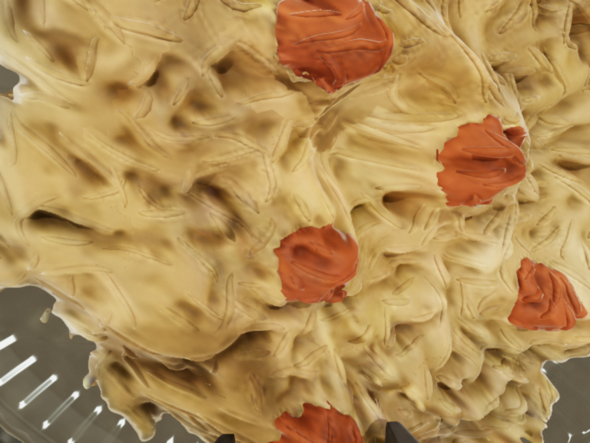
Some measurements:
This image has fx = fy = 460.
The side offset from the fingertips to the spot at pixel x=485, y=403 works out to 5 cm to the right.
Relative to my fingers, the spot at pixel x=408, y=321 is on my right.
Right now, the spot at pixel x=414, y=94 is 8 cm from the gripper tips.
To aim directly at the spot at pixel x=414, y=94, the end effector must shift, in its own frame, up.
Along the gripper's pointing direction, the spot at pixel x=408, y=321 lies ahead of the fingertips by 2 cm.
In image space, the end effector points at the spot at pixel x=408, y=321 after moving up.
